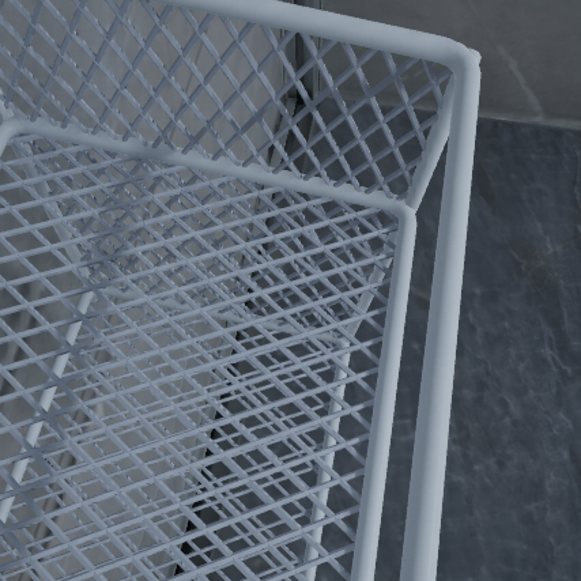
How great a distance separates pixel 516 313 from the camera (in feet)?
1.761

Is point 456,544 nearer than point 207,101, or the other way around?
point 207,101

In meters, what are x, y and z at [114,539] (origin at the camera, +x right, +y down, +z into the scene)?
(-0.032, 0.045, 0.106)

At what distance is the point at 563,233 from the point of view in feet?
1.886

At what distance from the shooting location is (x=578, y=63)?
0.636 metres

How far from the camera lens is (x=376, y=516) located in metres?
0.111

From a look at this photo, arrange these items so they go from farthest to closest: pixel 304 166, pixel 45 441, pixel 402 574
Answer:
pixel 304 166, pixel 45 441, pixel 402 574

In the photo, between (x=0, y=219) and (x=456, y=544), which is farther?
(x=456, y=544)

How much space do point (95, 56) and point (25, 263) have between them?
44mm

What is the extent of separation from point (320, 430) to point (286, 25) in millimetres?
417

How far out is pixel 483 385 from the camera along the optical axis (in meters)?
0.506

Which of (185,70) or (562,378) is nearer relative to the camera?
(185,70)

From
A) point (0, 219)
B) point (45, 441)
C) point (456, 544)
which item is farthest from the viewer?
point (456, 544)

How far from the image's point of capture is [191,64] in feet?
0.391

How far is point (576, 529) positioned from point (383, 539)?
0.146 metres

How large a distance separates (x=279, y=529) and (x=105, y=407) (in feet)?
0.693

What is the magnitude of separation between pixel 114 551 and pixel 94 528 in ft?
0.146

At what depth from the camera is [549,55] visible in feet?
2.079

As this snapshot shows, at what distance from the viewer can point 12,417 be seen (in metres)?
0.221

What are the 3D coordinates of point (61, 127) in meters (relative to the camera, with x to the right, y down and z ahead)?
(-0.053, -0.037, 0.143)

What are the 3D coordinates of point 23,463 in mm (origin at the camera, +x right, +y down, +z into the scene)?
(-83, 54, 185)

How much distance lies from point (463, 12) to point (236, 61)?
265mm

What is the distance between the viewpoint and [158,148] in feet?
0.469
